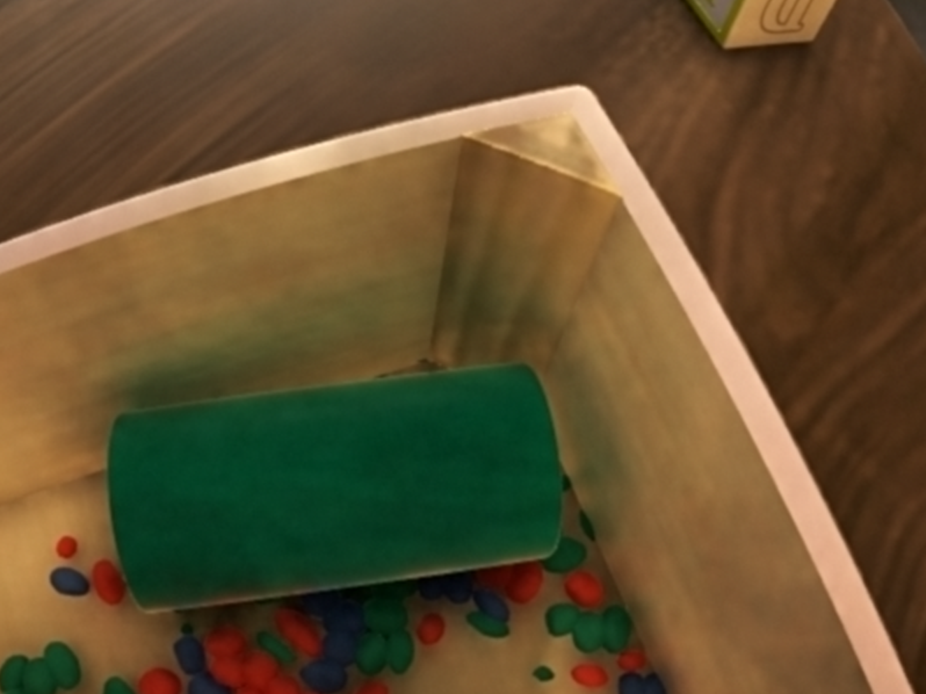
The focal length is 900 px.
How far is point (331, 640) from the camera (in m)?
0.130
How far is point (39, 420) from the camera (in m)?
0.115
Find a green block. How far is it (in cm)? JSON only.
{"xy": [262, 491], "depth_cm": 11.0}
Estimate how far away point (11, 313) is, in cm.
9.2
